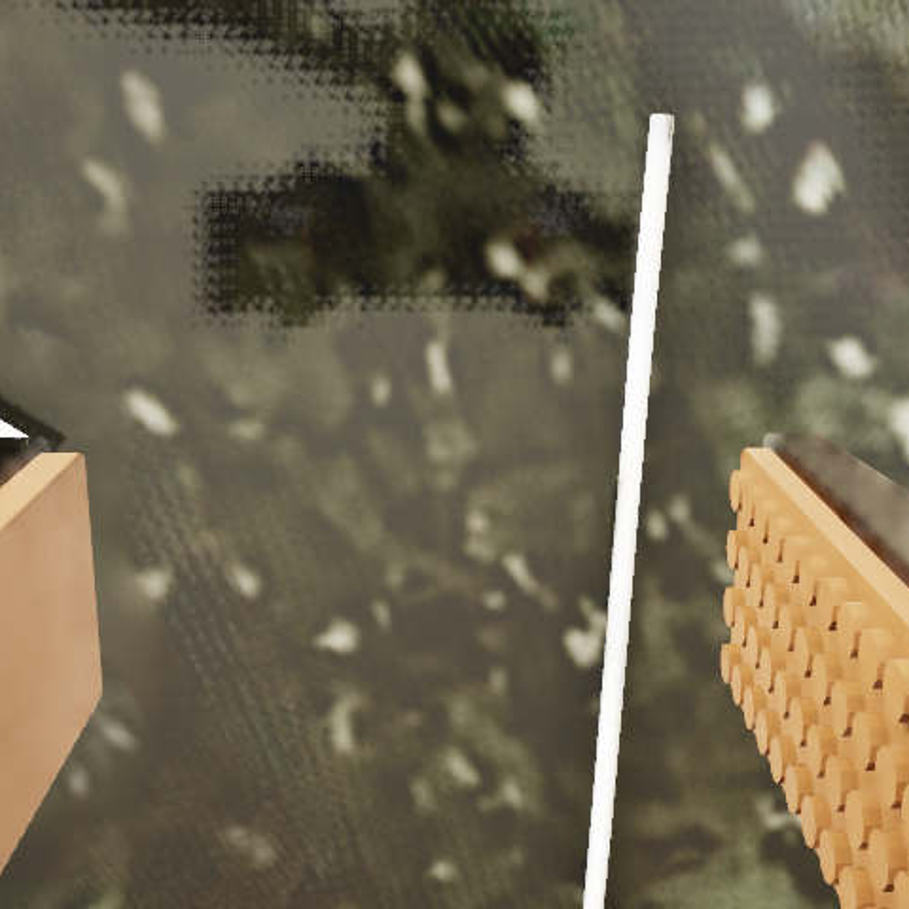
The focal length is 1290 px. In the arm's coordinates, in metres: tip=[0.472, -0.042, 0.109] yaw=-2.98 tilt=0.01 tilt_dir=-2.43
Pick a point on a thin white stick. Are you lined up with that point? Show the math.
Thin white stick: pixel (605, 807)
Where the gripper would land: (420, 355)
Error right in the picture: about 0.030 m
Error up in the picture: about -0.074 m
Picture right, in the arm's axes = (cos(yaw), sin(yaw)) = (cos(-2.98), sin(-2.98)) = (-0.987, -0.161)
Picture up, in the arm's axes = (-sin(yaw), cos(yaw)) = (0.161, -0.987)
Move = error right * picture right + error up * picture up = 0.030 * (-0.987, -0.161) + (-0.074) * (0.161, -0.987) = (-0.042, 0.068) m
New position = tip + move = (0.472, -0.042) + (-0.042, 0.068) = (0.430, 0.026) m
Distance to move = sqrt((-0.042)^2 + 0.068^2) = 0.080 m
Lined up (within 0.02 m)? 0.080 >= 0.02, so no
